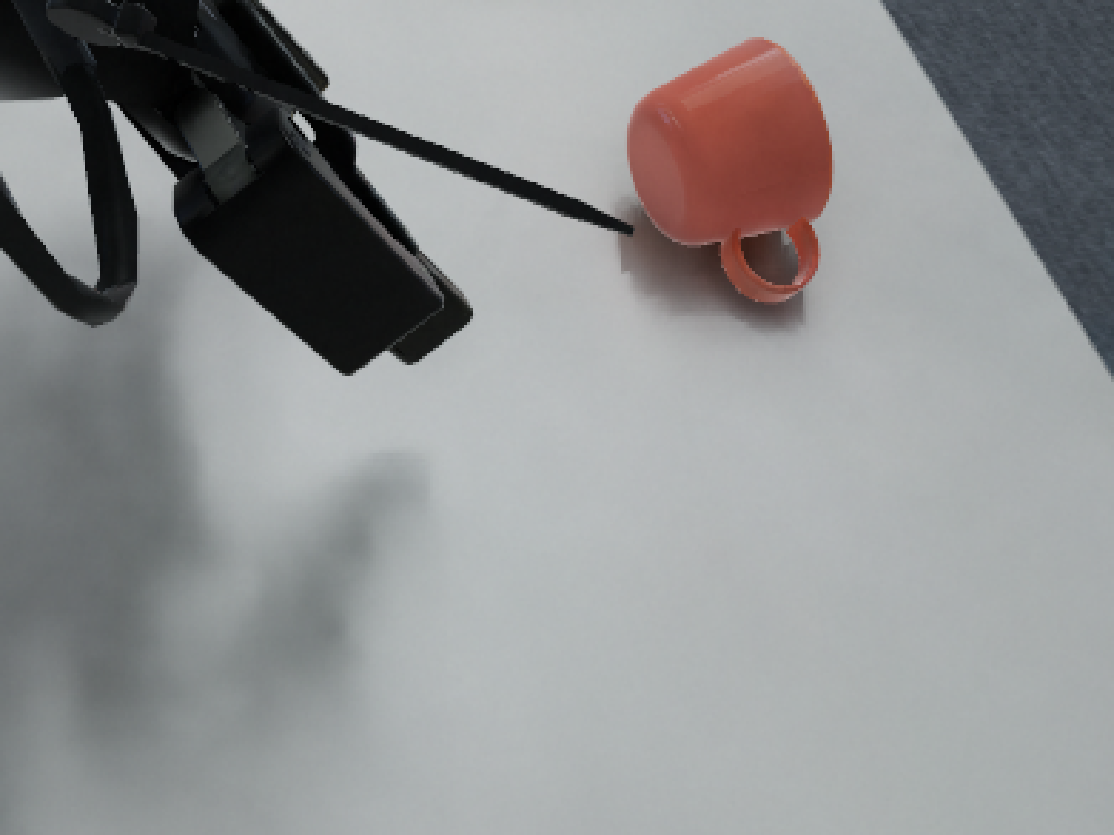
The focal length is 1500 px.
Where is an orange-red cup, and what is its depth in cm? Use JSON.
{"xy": [759, 161], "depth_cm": 42.2}
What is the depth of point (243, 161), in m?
0.28
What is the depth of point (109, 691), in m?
0.33
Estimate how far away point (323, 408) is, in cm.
39.1
